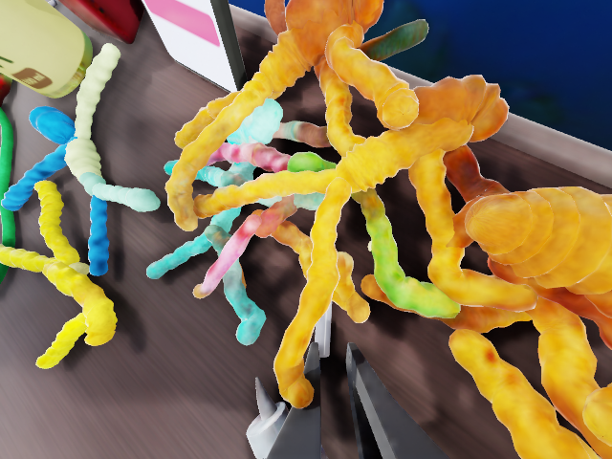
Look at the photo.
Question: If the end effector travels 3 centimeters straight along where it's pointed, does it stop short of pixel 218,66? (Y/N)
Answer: Y.

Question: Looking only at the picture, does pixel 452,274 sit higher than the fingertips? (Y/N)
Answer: Y.

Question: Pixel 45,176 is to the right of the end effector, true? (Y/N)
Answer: N.

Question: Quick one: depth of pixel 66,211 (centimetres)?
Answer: 16.8 centimeters.

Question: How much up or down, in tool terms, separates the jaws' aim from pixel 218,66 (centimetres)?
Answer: Up by 13.2 centimeters.

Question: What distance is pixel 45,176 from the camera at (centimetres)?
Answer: 16.5 centimeters.

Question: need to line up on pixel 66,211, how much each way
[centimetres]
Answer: Left by 19.4 centimeters and up by 4.2 centimeters.

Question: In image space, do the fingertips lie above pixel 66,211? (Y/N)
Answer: N.

